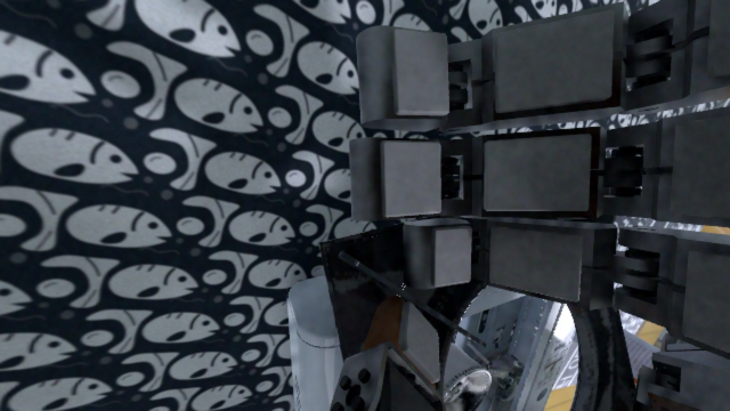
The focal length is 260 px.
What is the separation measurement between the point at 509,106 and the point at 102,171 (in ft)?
0.656

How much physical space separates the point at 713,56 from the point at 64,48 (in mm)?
239

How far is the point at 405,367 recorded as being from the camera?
94mm

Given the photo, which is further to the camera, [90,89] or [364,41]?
[90,89]

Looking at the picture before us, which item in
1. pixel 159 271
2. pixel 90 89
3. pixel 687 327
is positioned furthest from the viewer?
pixel 159 271

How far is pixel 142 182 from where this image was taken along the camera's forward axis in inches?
5.90

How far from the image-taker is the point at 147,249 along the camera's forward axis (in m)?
0.162

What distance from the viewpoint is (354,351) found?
12.8cm

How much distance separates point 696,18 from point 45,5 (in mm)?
239

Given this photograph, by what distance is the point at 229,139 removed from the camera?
16.2 cm

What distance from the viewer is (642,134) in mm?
86

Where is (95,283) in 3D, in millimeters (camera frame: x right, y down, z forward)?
(-162, 47, 156)

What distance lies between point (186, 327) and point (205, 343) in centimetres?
2.1

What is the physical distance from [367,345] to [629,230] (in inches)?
4.24

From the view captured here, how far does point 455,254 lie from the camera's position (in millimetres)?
117

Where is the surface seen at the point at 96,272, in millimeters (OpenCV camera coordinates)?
(-160, 40, 154)

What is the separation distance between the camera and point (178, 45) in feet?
0.452

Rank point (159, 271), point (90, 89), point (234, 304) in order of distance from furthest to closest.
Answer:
point (234, 304) > point (159, 271) > point (90, 89)

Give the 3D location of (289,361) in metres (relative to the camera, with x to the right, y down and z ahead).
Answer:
(-0.070, 0.144, 0.239)

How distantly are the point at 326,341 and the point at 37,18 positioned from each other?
0.673 feet

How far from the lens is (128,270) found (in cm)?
16.1

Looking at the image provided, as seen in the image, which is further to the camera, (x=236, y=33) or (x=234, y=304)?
(x=234, y=304)

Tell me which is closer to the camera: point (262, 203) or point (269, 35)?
point (269, 35)
